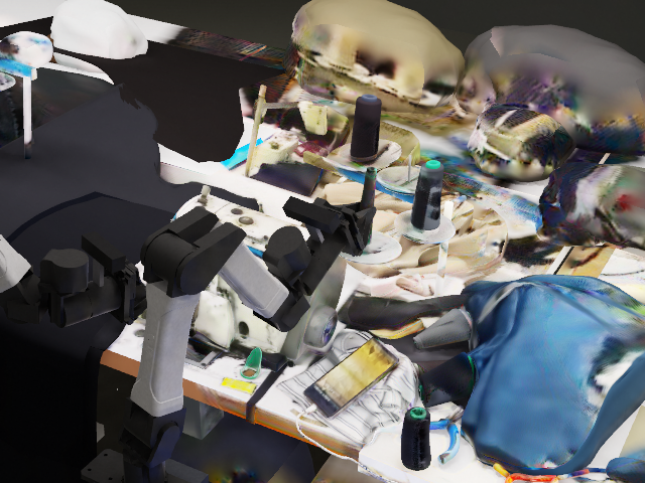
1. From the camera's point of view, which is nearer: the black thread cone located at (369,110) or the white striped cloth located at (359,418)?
The white striped cloth.
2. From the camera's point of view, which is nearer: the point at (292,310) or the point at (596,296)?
The point at (292,310).
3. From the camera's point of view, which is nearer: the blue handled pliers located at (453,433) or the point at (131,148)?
The blue handled pliers located at (453,433).
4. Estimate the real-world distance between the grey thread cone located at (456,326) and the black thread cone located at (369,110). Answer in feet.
1.5ft.
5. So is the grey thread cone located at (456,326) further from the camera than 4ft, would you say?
Yep.
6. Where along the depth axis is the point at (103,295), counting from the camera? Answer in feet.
5.7ft.
